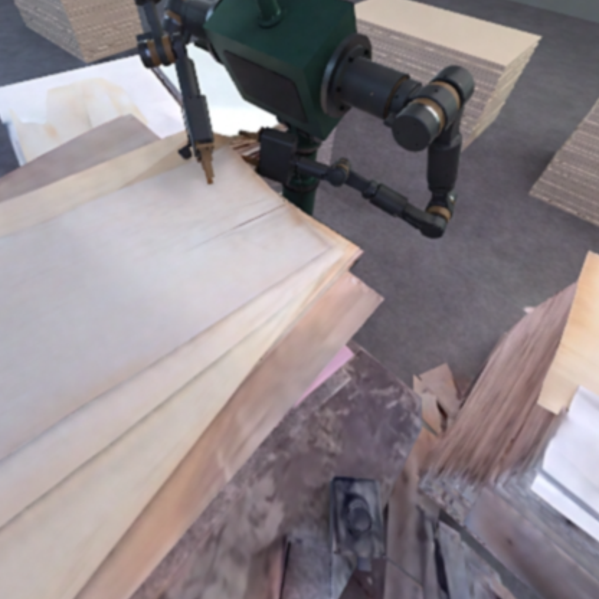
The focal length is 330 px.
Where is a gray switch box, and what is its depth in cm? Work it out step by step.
Pixel: (360, 500)
Edges: (329, 523), (383, 523)
Span in pixels = 383 - 329 = 54 px
Physical span ≈ 7.6 cm
Depth = focal length * physical span / span in pixels = 330 * 7.6 / 54 = 46.4 cm
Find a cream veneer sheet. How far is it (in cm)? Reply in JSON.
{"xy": [17, 595], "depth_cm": 40.7}
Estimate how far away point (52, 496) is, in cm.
46.5
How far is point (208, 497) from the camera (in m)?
0.489
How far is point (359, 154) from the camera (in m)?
2.427
